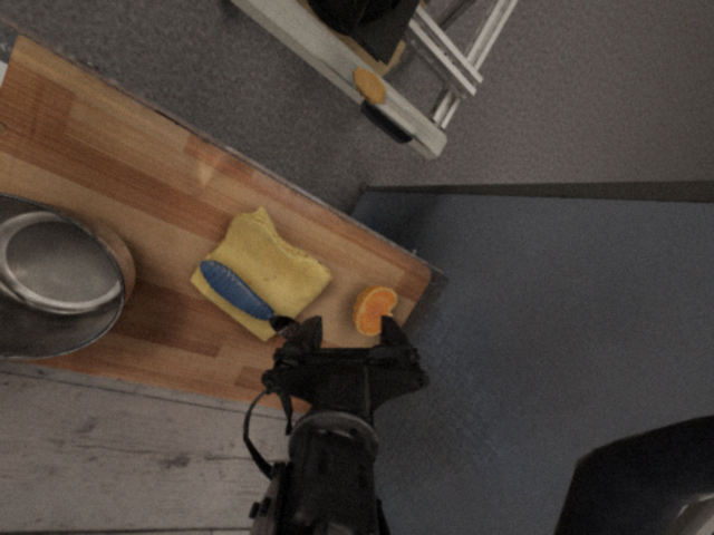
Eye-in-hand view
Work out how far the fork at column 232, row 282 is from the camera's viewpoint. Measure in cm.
22.2 centimetres, roughly.
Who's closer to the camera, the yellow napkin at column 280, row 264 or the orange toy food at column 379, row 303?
The nearer one is the yellow napkin.
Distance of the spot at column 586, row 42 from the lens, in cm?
Approximately 94.0 centimetres.
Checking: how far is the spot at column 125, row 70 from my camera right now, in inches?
It's roughly 23.6 inches from the lens.
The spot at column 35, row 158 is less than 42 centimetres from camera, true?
Yes
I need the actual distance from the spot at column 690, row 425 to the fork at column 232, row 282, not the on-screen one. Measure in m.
Approximately 0.247 metres.
